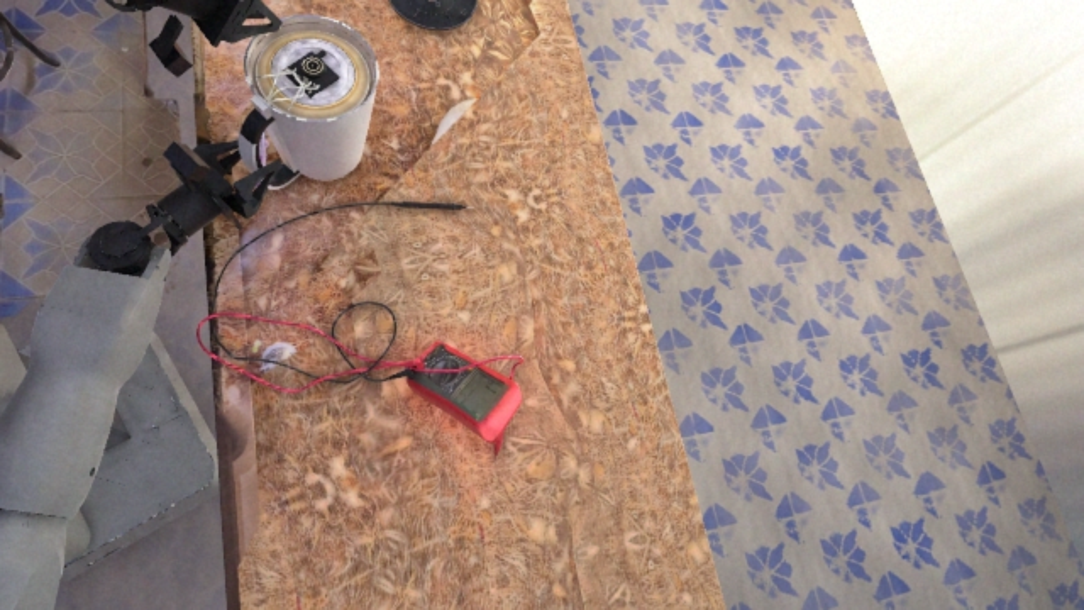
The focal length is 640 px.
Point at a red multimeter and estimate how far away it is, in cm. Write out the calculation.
Pixel: (493, 407)
Opposite edges: (449, 413), (481, 364)
Span in the image = sqrt((481 - 449)^2 + (413 - 364)^2) = 59 px
Real span: about 8.0 cm
Depth = focal length * real span / span in the image = 640 * 8.0 / 59 = 86.8 cm
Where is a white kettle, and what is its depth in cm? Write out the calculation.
Pixel: (334, 90)
Opposite edges: (304, 174), (315, 15)
Span in the image = sqrt((315 - 304)^2 + (174 - 15)^2) = 159 px
Real span: about 22.2 cm
Depth = focal length * real span / span in the image = 640 * 22.2 / 159 = 89.4 cm
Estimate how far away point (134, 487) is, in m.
1.459
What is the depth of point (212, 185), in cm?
82.8
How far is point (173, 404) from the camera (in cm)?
153.2
